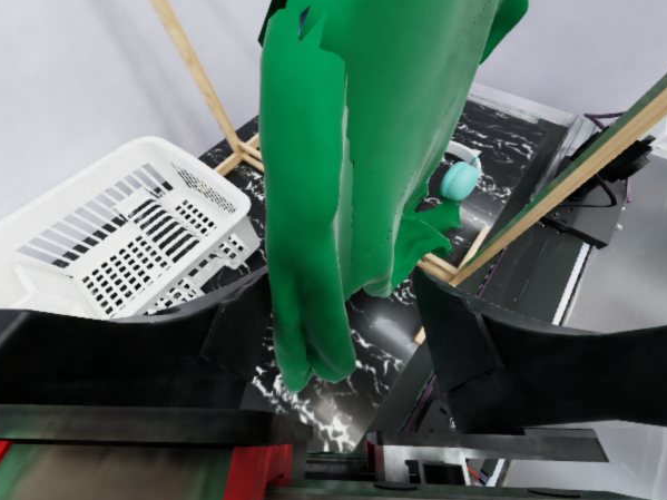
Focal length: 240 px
Prompt: I'd like the distance from the camera to the white plastic basket near x=41, y=286.
Response: about 43 centimetres

Prompt: Which would the camera see as farther away: the wooden rack near x=623, y=128 or the spot at x=512, y=360?
Response: the wooden rack near x=623, y=128

Prompt: How far is the spot at x=136, y=198 from me, looking through this camera?
Response: about 52 centimetres

Prompt: Which is closest to the camera between the spot at x=148, y=110 and the spot at x=108, y=40?
Response: the spot at x=108, y=40

Prompt: Tell me the distance between the camera and the spot at x=600, y=61.
Response: about 55 centimetres

Prompt: Would you say the spot at x=666, y=16 sits under 30 centimetres away from the camera? Return a boolean.
Response: false

Prompt: Depth to the spot at x=441, y=316, please.
Response: about 11 centimetres

